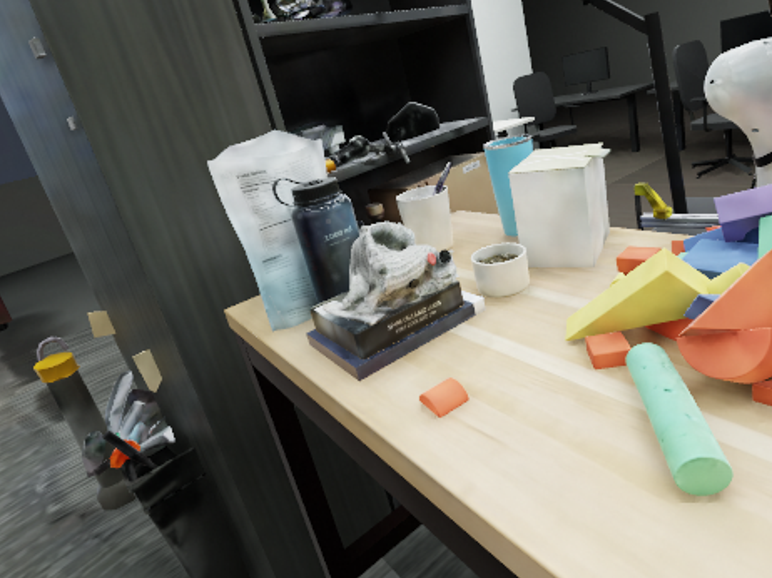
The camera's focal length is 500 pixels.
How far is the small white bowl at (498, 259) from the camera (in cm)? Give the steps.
Actual span ≈ 7.6 cm
Edge pixels: (474, 273), (527, 267)
Apparent span = √((527 - 474)² + (273 - 267)²) = 53 px
Depth = focal length · actual span / apparent span = 500 · 7.6 / 53 = 71.7 cm
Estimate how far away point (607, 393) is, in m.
0.48
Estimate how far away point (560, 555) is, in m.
0.34
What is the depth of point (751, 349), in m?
0.41
